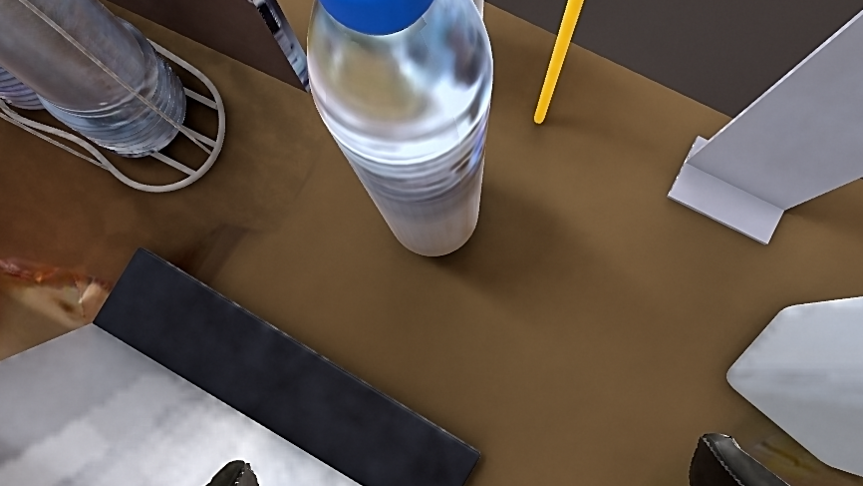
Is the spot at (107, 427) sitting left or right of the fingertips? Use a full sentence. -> Compared with the jaws, the spot at (107, 427) is off to the left.
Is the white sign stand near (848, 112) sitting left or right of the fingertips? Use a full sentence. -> Compared with the jaws, the white sign stand near (848, 112) is off to the right.
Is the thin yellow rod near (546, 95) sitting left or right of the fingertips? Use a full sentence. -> Compared with the jaws, the thin yellow rod near (546, 95) is off to the right.
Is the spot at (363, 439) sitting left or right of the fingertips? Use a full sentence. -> Compared with the jaws, the spot at (363, 439) is off to the left.
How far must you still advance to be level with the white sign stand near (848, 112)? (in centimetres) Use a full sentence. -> The approach depth from the fingertips to the white sign stand near (848, 112) is about 15.5 cm.
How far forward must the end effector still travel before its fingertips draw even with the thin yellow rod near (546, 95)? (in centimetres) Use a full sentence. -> In the gripper's forward direction, the gap from the tips to the thin yellow rod near (546, 95) measures 23.3 cm.
